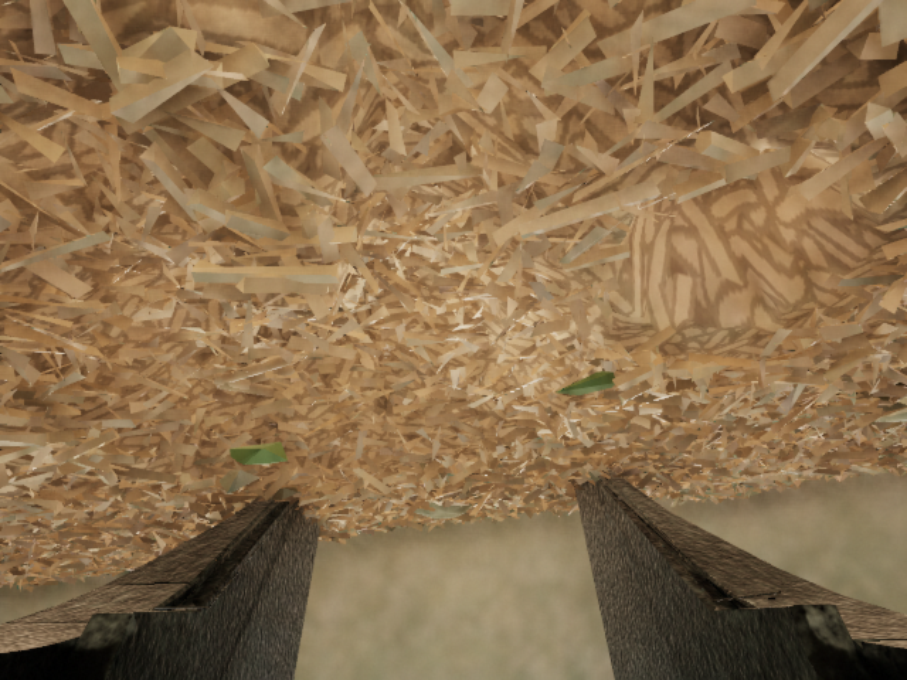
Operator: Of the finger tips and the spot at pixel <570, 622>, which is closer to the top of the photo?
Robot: The finger tips.
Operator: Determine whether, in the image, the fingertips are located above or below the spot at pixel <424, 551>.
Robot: Above.
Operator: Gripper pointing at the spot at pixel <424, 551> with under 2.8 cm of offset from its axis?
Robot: No.
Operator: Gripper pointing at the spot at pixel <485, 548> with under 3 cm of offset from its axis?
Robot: No.
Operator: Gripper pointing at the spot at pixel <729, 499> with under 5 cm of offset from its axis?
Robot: No.
